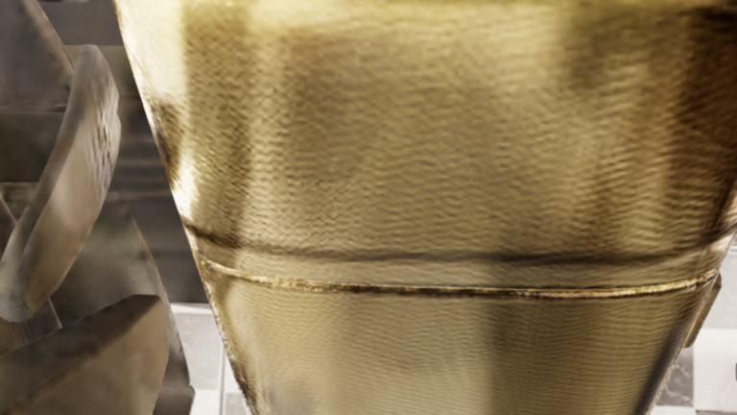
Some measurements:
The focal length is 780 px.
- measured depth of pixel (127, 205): 0.120 m
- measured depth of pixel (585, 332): 0.098 m
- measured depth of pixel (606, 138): 0.074 m
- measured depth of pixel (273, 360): 0.108 m
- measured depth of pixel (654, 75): 0.068 m
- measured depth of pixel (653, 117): 0.072 m
